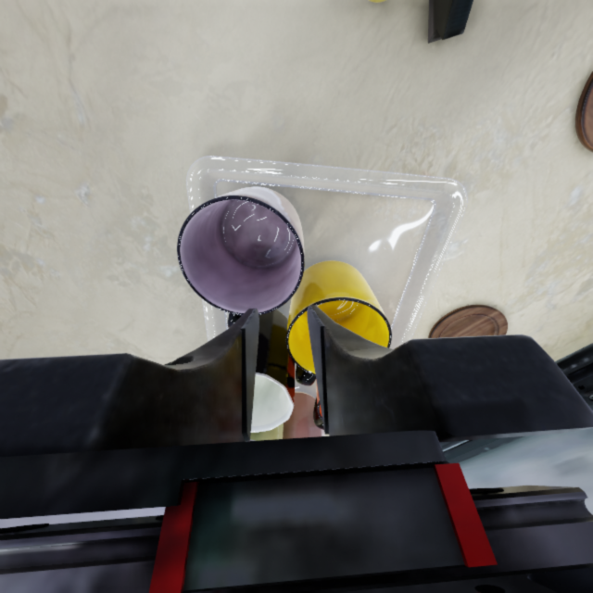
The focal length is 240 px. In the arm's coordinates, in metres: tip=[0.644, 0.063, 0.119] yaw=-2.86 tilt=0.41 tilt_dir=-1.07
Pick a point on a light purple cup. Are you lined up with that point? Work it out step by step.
Light purple cup: pixel (262, 265)
Where the gripper would land: (292, 242)
Error right in the image ~ -0.032 m
Error up in the image ~ -0.024 m
Image right, in the arm's axes = (cos(yaw), sin(yaw)) = (cos(-2.86), sin(-2.86)) = (-0.961, -0.278)
Image up, in the arm's axes = (-sin(yaw), cos(yaw)) = (0.278, -0.961)
Move = error right * image right + error up * image up = -0.032 * (-0.961, -0.278) + (-0.024) * (0.278, -0.961) = (0.024, 0.032) m
Target = tip + move = (0.644, 0.063) + (0.024, 0.032) = (0.668, 0.095) m
Length of the move = sqrt(0.024**2 + 0.032**2) = 0.040 m
Lined up (within 0.02 m)? 0.040 >= 0.02, so no
